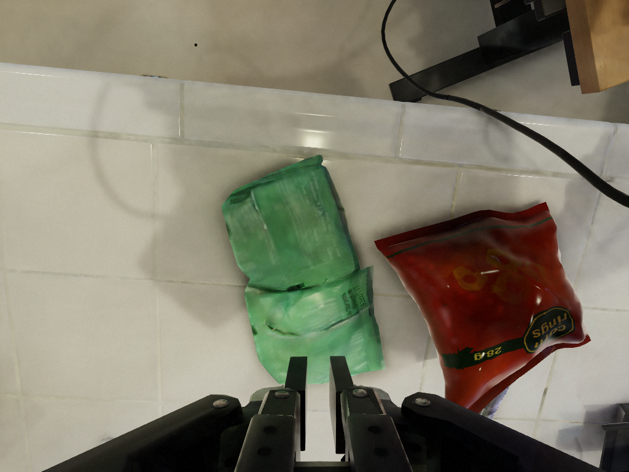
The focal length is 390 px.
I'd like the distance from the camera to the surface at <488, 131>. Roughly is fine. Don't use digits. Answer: Twenty-eight centimetres.
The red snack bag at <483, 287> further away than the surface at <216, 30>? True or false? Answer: False.
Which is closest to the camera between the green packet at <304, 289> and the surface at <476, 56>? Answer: The green packet at <304, 289>.
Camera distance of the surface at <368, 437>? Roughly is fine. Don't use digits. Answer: Nine centimetres.
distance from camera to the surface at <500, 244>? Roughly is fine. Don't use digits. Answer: Twenty-six centimetres.
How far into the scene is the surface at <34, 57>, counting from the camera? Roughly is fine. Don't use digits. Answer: One hundred eight centimetres.
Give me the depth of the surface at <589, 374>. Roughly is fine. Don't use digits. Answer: Thirty-four centimetres.
